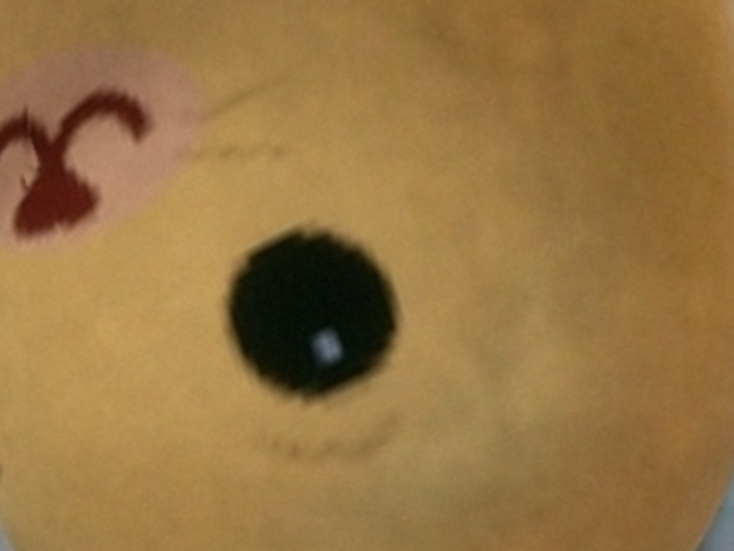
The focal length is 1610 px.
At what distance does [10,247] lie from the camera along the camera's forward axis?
5.19 inches

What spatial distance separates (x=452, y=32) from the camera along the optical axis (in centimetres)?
12.3

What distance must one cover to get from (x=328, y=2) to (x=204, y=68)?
11mm

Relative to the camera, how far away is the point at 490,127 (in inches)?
4.80

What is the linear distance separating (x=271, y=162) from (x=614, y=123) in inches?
1.11

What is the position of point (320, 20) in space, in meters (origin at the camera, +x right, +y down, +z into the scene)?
(-0.004, -0.019, 0.122)

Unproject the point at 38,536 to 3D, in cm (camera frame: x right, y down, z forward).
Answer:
(-2.9, 2.3, 14.2)

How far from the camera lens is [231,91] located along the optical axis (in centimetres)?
12.2

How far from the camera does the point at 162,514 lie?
0.128m

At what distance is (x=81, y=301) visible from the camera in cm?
12.6

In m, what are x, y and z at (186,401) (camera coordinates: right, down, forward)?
(-0.014, 0.010, 0.123)

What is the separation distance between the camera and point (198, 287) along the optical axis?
0.121 meters

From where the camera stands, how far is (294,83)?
0.121 m

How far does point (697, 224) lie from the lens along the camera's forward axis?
0.440 ft
